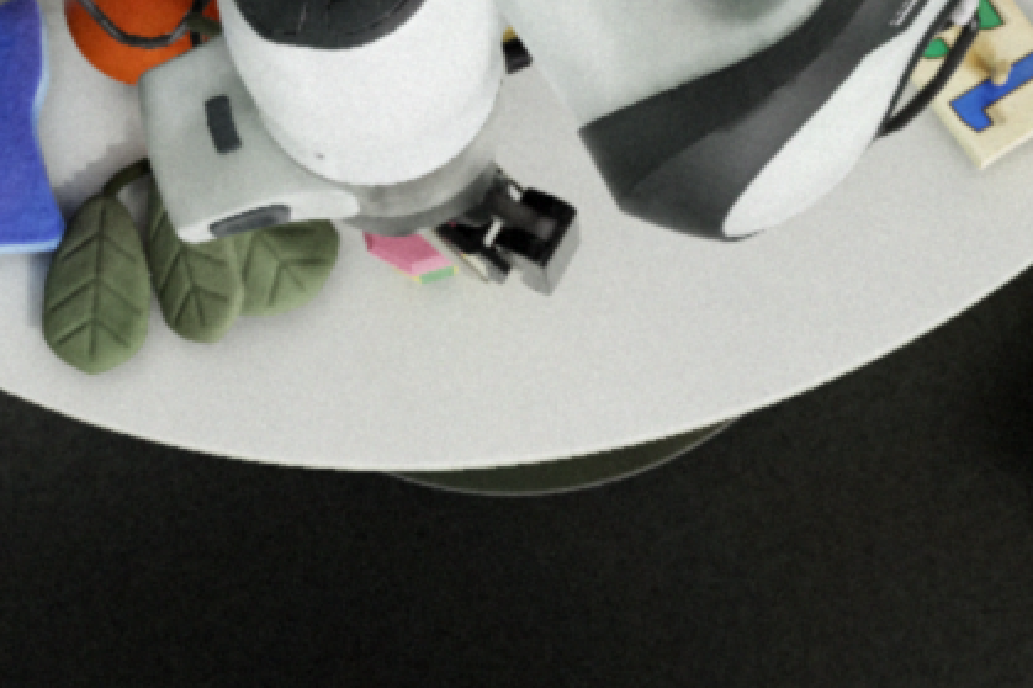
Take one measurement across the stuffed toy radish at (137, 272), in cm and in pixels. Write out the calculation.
Physical size: about 10.0 cm
Opposite edges: (57, 245), (261, 315)
Size in pixels = sqrt((261 - 57)^2 + (315 - 245)^2) = 216 px
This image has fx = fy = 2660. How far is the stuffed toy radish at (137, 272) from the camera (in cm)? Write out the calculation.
Depth = focal length * physical size / size in pixels = 2660 * 10.0 / 216 = 123.1 cm
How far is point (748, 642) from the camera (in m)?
2.165
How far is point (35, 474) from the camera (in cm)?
228.7
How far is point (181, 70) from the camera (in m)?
0.955
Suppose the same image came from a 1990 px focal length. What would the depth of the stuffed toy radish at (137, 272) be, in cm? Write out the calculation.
Depth = focal length * physical size / size in pixels = 1990 * 10.0 / 216 = 92.1 cm
